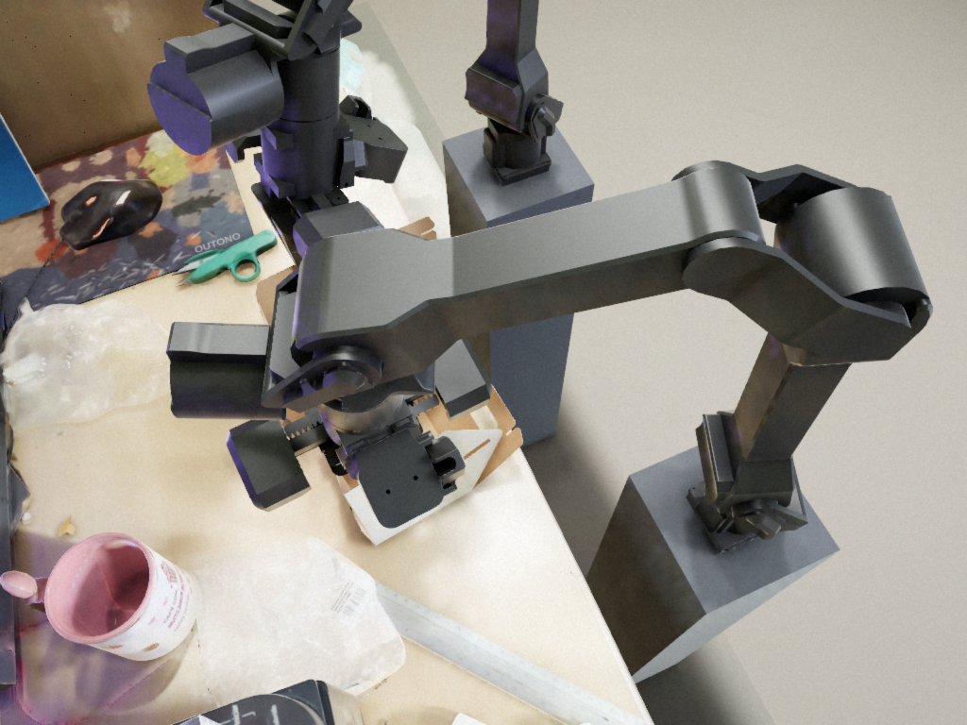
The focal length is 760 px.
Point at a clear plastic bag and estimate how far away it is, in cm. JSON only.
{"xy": [92, 364], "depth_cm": 73.6}
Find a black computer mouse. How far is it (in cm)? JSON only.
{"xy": [101, 211], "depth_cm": 85.1}
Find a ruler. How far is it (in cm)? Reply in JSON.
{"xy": [428, 635], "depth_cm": 65.2}
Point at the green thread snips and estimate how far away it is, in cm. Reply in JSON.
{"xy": [256, 245], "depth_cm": 84.8}
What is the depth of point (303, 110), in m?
0.526
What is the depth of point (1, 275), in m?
0.849
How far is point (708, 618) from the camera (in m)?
0.722
